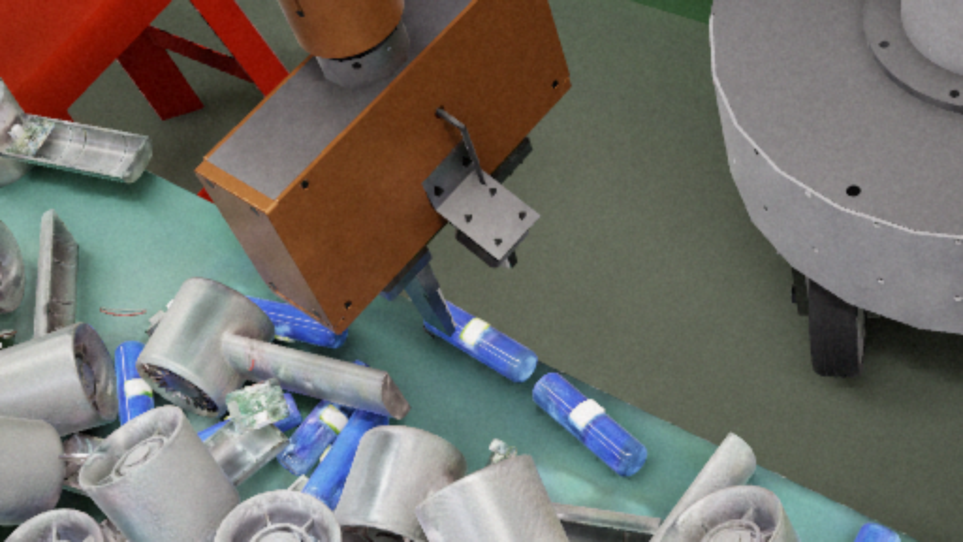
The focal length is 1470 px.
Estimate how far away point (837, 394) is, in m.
1.522
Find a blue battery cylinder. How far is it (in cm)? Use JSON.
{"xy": [508, 352], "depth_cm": 71.1}
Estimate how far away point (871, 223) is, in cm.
123.6
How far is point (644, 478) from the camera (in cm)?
67.2
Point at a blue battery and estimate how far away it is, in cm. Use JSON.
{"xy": [561, 396], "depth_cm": 68.8}
